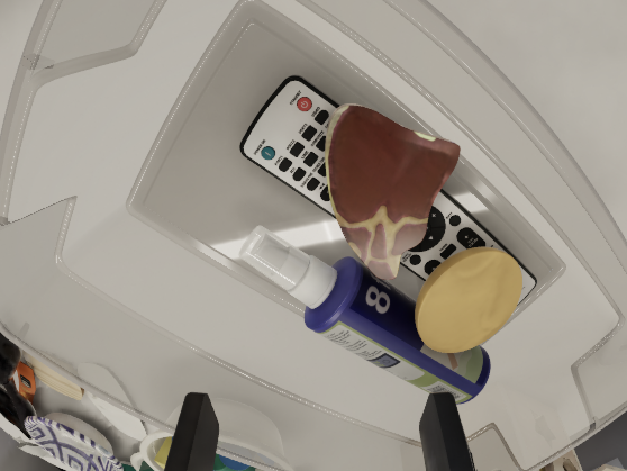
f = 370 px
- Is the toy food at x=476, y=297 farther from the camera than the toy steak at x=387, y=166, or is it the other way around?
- The toy food lies farther out.
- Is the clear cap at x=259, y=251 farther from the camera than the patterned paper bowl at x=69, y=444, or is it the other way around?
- The patterned paper bowl lies farther out.
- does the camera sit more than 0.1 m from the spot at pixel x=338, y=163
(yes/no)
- yes
